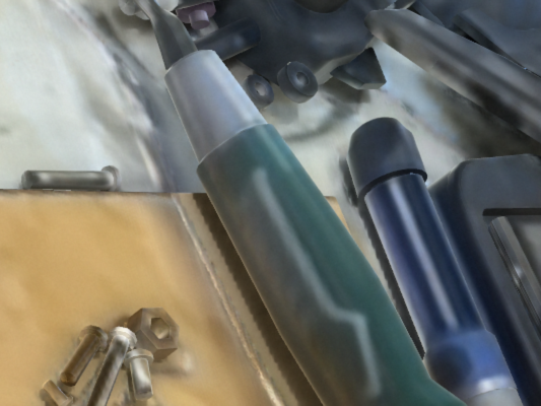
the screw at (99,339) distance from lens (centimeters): 51.2
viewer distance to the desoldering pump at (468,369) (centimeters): 58.3
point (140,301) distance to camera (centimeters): 53.4
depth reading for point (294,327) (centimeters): 54.0
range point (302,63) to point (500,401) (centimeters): 10.1
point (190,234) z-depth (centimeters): 55.6
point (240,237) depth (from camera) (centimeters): 54.8
